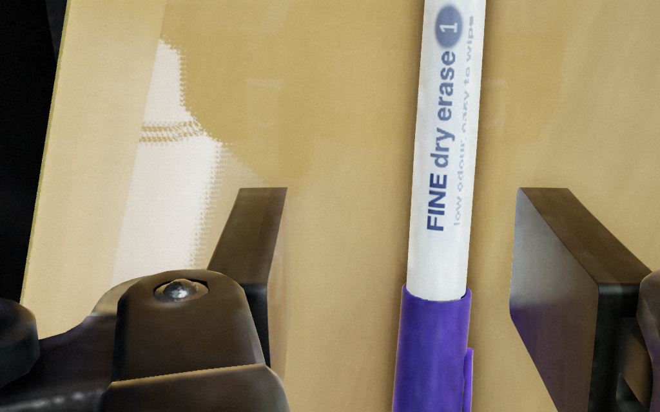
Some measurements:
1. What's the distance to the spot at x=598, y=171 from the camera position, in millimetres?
Approximately 153 millimetres
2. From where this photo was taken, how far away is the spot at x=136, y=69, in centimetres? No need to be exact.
Approximately 15 centimetres
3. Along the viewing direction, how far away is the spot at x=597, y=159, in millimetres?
Approximately 152 millimetres
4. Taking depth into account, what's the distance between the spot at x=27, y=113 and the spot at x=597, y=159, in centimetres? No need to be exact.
Approximately 23 centimetres
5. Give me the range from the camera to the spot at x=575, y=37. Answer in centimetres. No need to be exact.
Approximately 14 centimetres
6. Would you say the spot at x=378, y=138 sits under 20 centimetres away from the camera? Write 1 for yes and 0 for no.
1
